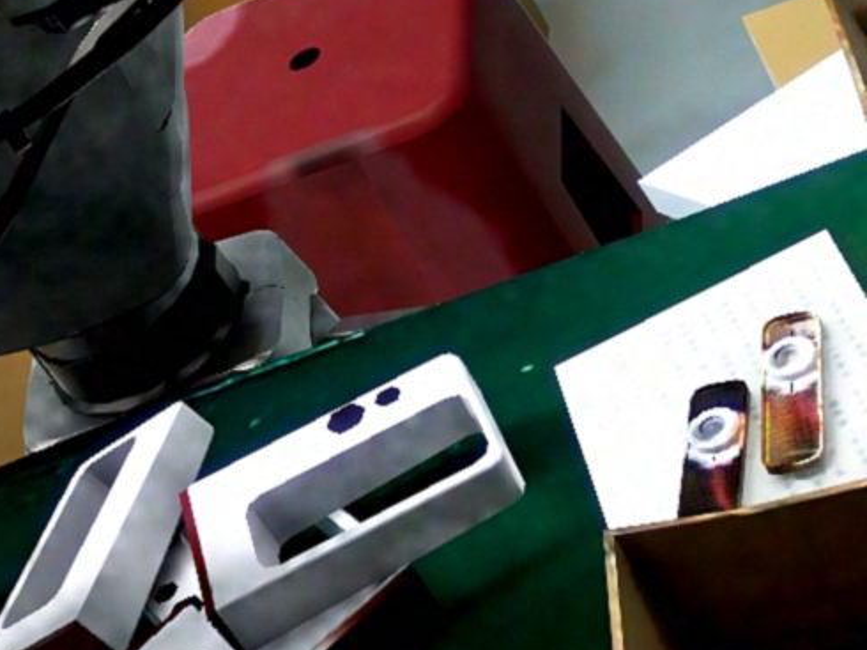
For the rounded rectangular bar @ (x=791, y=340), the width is 2.0 centimeters.
